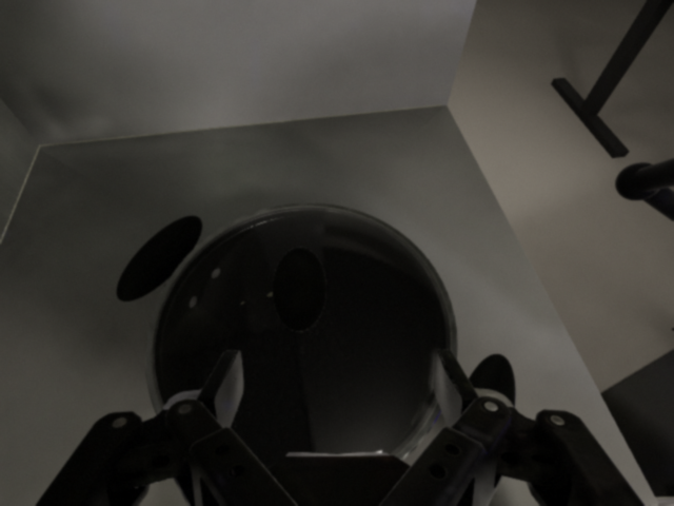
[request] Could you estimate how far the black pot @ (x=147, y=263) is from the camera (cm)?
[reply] 31.6
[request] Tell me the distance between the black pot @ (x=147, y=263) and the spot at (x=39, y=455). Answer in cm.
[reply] 20.1
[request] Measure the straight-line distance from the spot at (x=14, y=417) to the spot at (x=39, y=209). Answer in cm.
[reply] 26.9
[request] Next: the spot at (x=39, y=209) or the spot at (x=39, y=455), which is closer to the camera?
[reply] spot at (x=39, y=455)
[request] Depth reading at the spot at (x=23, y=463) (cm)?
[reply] 32.8
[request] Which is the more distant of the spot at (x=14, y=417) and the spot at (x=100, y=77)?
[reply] spot at (x=100, y=77)
